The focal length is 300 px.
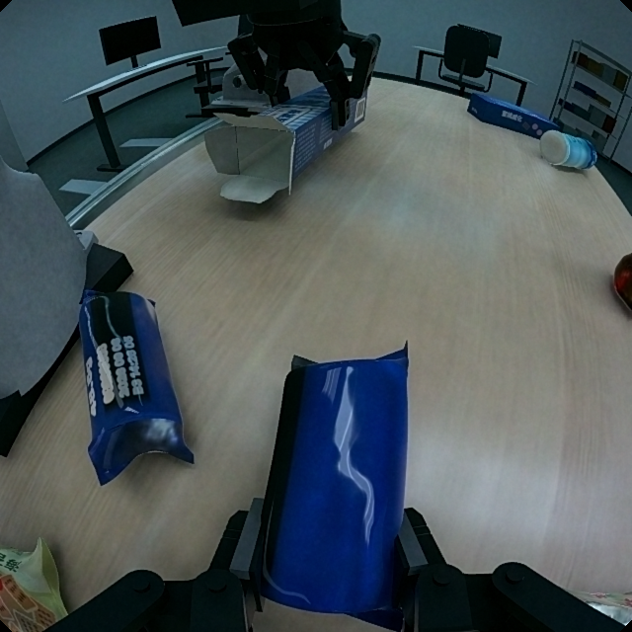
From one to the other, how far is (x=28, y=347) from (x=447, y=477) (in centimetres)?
24.0

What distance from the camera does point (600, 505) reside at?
97 millimetres

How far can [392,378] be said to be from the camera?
9.4 cm

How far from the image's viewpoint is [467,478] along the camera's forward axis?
0.12 meters

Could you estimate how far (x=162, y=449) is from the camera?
0.365 ft

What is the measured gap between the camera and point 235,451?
0.430 ft

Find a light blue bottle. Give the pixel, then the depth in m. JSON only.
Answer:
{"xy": [582, 157], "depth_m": 0.345}

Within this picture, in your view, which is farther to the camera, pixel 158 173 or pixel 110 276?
pixel 158 173

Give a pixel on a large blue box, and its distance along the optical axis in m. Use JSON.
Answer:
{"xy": [482, 106], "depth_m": 0.451}

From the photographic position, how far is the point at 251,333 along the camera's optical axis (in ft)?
0.56

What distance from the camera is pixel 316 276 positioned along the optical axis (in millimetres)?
197

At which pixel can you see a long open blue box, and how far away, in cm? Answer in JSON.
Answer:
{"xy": [247, 152], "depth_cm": 23.8}

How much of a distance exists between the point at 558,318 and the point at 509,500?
0.14 metres

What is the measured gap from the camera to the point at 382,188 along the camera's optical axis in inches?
10.49

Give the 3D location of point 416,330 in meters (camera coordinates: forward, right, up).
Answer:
(0.172, 0.059, -0.008)

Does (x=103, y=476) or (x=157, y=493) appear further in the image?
(x=157, y=493)

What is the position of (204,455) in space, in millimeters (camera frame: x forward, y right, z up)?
(129, -54, -68)

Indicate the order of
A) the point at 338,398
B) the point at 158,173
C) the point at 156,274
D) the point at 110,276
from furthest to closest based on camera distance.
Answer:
the point at 158,173 > the point at 156,274 > the point at 110,276 > the point at 338,398

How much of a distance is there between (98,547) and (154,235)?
0.758ft

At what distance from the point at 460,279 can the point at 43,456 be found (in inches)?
11.83
